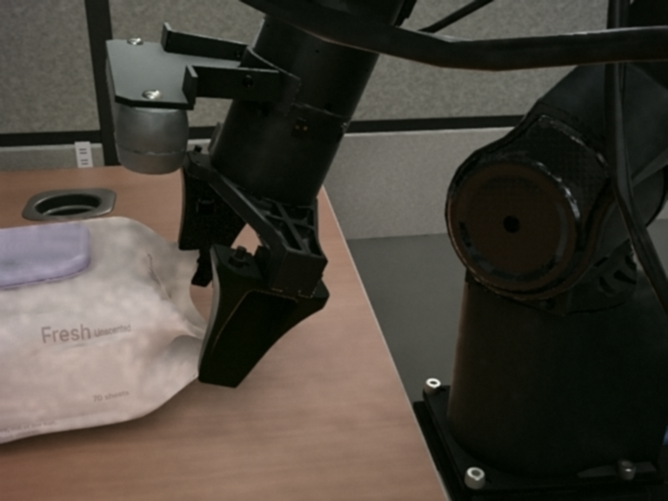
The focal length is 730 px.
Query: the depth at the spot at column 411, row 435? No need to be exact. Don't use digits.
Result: Thirty-five centimetres.
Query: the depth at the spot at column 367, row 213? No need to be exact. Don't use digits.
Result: Eighty-one centimetres.
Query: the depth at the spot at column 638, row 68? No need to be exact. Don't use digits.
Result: Twenty-five centimetres.
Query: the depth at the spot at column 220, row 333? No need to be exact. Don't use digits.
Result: Thirty-four centimetres.
